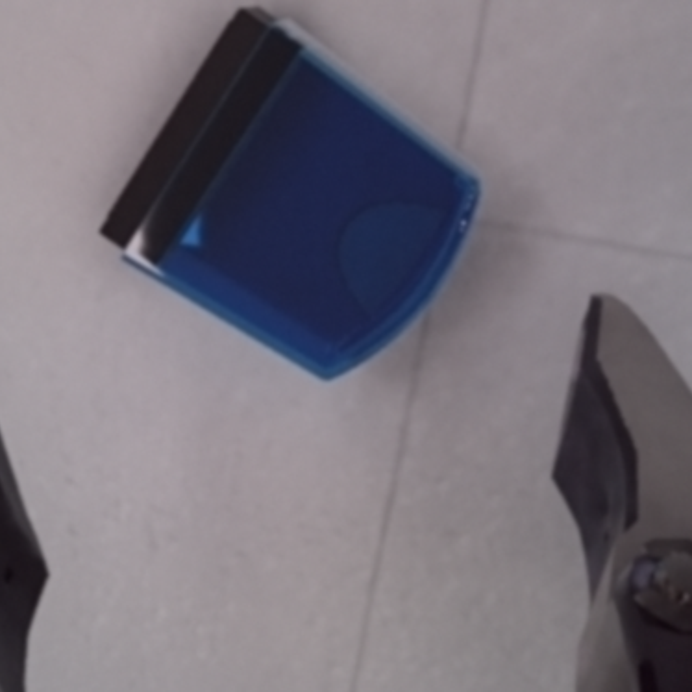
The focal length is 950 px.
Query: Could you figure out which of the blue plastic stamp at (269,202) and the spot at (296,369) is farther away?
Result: the spot at (296,369)
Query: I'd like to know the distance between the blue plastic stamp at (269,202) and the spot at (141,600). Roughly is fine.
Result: ~4 in
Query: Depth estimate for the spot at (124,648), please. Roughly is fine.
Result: ~9 in
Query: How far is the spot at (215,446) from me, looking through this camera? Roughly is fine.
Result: ~8 in
